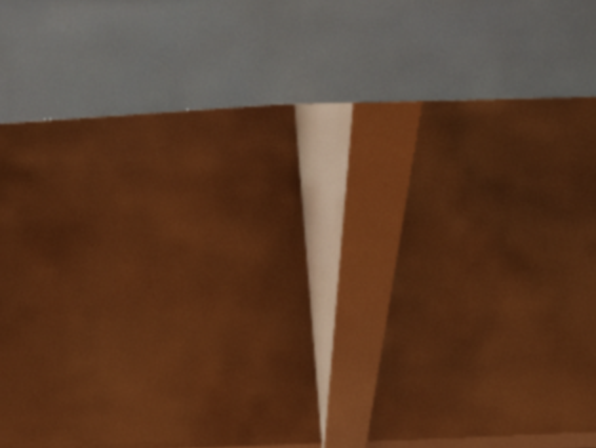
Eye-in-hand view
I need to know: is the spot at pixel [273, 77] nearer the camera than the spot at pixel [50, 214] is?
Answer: Yes
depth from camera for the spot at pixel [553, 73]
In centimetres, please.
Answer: About 12.4 cm
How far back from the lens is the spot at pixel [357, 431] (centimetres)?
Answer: About 54.8 cm
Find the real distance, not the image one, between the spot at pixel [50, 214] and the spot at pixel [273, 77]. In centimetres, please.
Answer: About 59.8 cm
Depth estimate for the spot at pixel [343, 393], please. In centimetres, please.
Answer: About 51.4 cm
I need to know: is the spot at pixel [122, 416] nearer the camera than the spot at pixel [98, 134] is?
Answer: Yes
